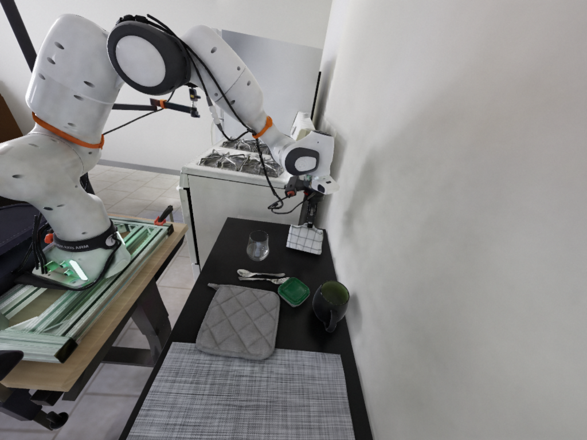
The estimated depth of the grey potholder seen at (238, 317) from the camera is 0.60 meters.
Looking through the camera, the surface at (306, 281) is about 0.76 meters away.
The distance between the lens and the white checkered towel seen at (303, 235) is 0.85 meters.
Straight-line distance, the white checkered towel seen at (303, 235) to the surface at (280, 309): 0.31 meters.
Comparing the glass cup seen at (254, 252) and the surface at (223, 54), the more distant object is the glass cup seen at (254, 252).
